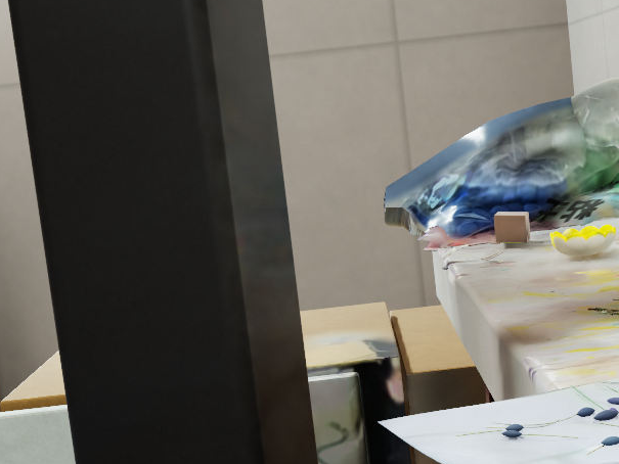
Can you tell if the scalloped bowl at (589, 235) is more than 2.4m away from the camera?
(A) Yes
(B) No
B
i need the depth for point (280, 420)
(A) 0.47m
(B) 0.93m
B
Of point (517, 80) and point (211, 91), which sits deeper in the scene?
(A) point (517, 80)
(B) point (211, 91)
A
How much more distant than point (330, 411) is point (377, 267)?
(A) 0.78m
(B) 2.03m
(C) 0.48m
(D) 1.26m
D
Along the viewing direction, how far away is point (448, 360)?
(A) 0.23m
(B) 0.44m
(C) 0.83m
(D) 1.58m
D
Estimate depth: point (425, 114).
(A) 1.91m
(B) 2.73m
(C) 1.33m
(D) 3.90m
B
